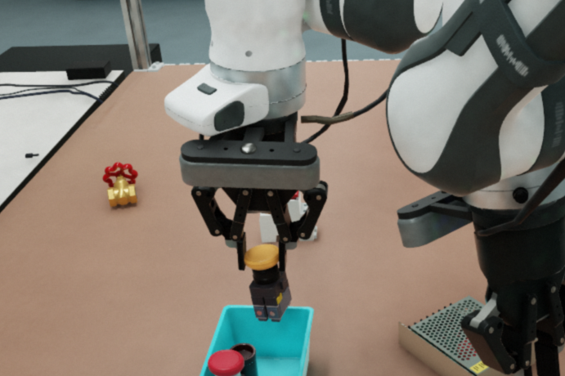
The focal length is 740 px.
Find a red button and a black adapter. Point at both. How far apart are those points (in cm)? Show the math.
Red button: at (222, 362), depth ≈ 77.8 cm
Black adapter: at (82, 73), depth ≈ 188.8 cm
Difference in the image plane ≈ 73.7 cm
Depth difference = 188.8 - 77.8 = 111.0 cm
Straight-line distance = √(difference in the image plane² + depth difference²) = √(73.7² + 111.0²) = 133.2 cm
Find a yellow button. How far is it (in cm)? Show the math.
Location: (263, 293)
Edge pixels: (260, 245), (276, 321)
Size in the image = √((276 - 260)² + (321 - 245)²) = 78 px
Real size ≈ 8.6 cm
Depth = focal length · real size / size in the image = 740 · 8.6 / 78 = 81.6 cm
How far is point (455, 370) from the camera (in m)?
0.842
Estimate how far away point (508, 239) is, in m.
0.577
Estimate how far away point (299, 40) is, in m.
0.656
